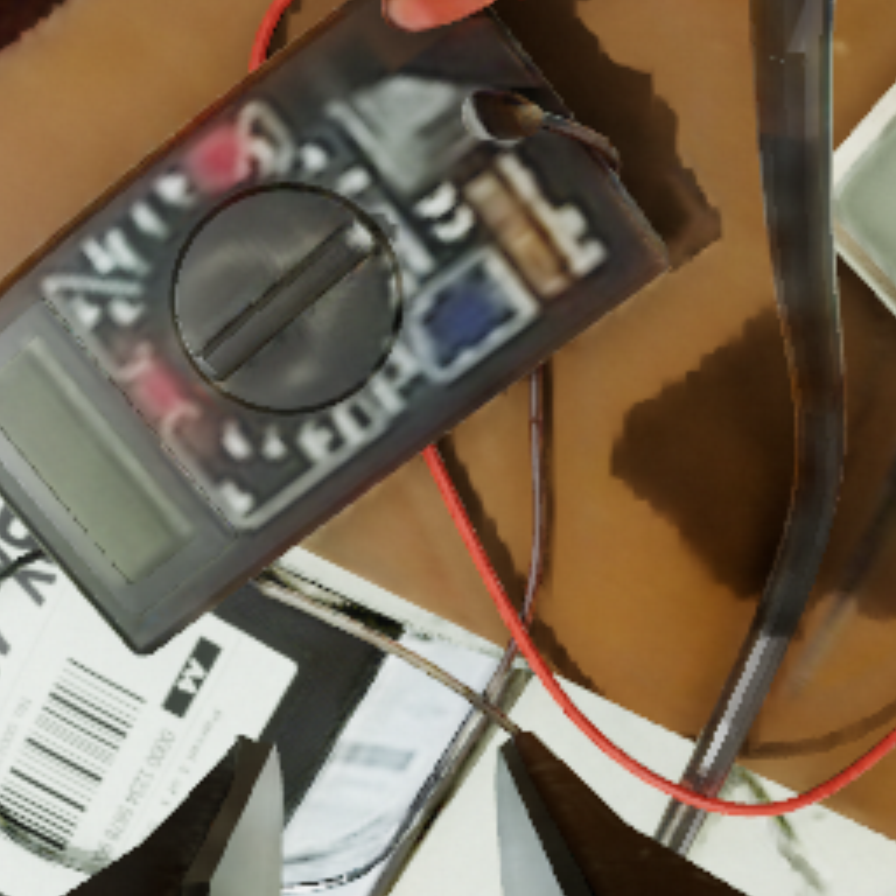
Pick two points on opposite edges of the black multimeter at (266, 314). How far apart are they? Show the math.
True size ≈ 12.3 cm
Endpoints: (10, 507), (559, 95)
Size in the image = √((559 - 10)² + (507 - 95)²) = 686 px
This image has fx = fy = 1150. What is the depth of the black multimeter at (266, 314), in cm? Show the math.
Distance from the camera = focal length · true size / size in the image = 1150 · 12.3 / 686 = 20.6 cm
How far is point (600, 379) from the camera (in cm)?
22.6
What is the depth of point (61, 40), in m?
0.20
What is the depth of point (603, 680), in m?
0.24
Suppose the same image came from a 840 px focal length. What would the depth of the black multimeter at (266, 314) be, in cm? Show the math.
Distance from the camera = focal length · true size / size in the image = 840 · 12.3 / 686 = 15.1 cm
